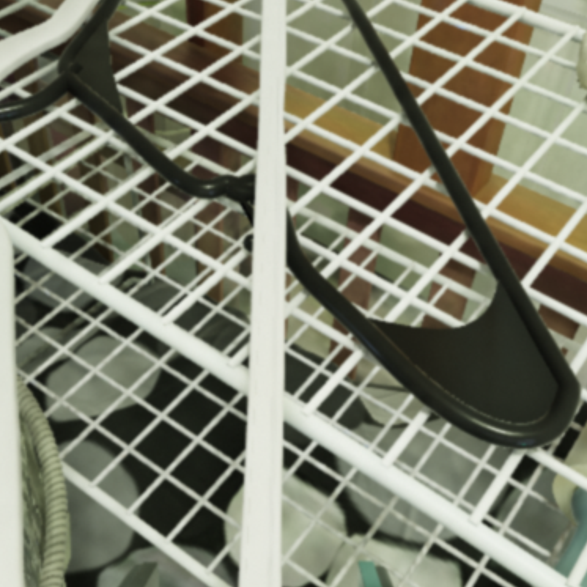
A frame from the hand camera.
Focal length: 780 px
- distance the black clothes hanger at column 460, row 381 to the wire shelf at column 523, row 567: 5.2 cm
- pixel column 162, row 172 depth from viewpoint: 27.7 cm
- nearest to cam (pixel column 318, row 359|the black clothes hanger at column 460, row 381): the black clothes hanger at column 460, row 381
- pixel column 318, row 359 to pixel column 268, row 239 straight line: 38.6 cm
